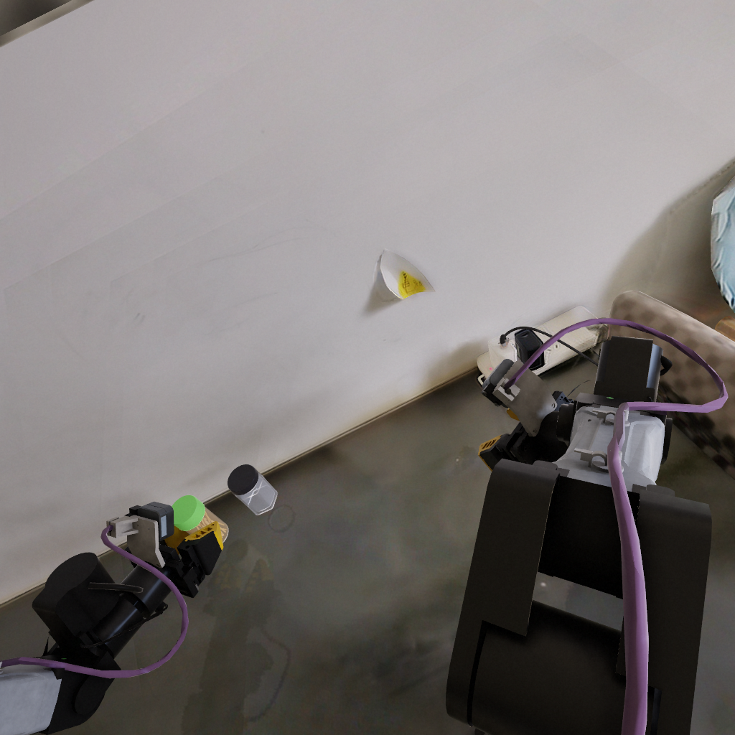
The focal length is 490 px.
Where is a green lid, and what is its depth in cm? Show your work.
Location: (186, 516)
Endpoints: (175, 501), (198, 524)
Apparent span = √((198 - 175)² + (524 - 501)²) = 33 px
Actual span ≈ 4.9 cm
Depth = focal length × actual span / apparent span = 490 × 4.9 / 33 = 72.8 cm
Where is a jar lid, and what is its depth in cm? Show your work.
Location: (242, 479)
Endpoints: (231, 491), (254, 467)
Apparent span = √((254 - 231)² + (491 - 467)²) = 33 px
Actual span ≈ 4.9 cm
Depth = focal length × actual span / apparent span = 490 × 4.9 / 33 = 72.8 cm
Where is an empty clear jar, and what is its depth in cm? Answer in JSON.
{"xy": [261, 495], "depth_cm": 77.0}
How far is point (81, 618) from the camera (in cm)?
54.5
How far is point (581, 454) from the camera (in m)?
0.258
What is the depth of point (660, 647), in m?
0.190
